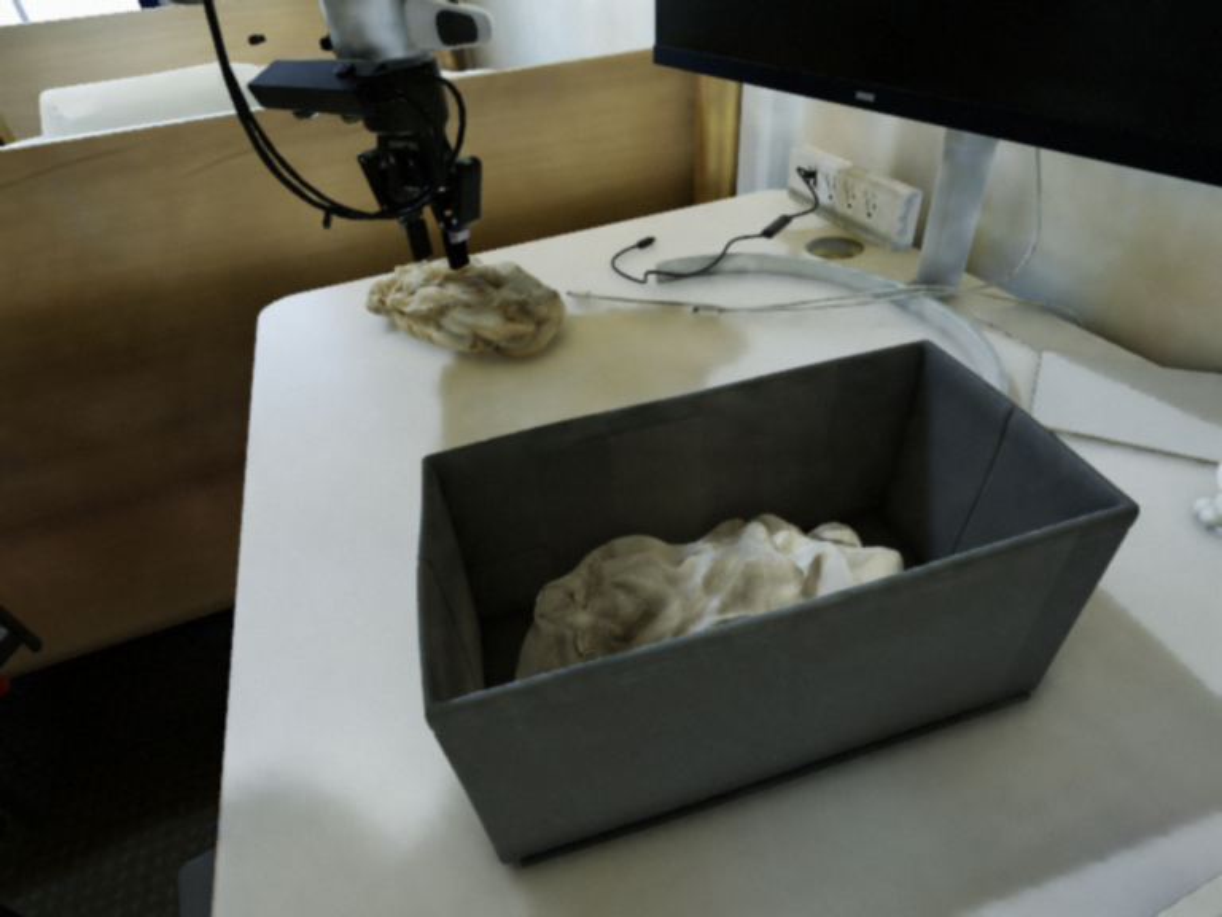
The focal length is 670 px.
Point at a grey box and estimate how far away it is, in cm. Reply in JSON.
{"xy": [605, 731], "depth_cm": 25.3}
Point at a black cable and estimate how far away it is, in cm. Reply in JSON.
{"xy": [772, 231], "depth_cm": 75.2}
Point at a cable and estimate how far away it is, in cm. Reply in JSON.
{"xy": [804, 308], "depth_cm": 65.0}
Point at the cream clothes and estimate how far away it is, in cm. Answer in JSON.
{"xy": [521, 320], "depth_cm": 62.3}
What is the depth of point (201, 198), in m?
0.79
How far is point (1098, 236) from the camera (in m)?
0.59
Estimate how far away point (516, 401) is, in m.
0.59
